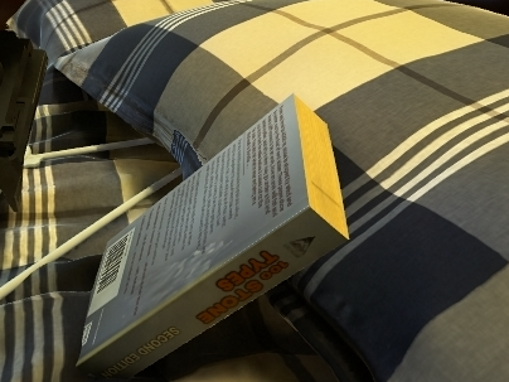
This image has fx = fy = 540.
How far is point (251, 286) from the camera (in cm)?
24.8
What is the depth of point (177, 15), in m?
0.535
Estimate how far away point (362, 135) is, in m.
0.309
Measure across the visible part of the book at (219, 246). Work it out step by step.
Physical size ≈ 17.4 cm
Edge pixels: (76, 362), (333, 155)
Size in the image = √((333 − 76)² + (362 − 155)²) = 330 px
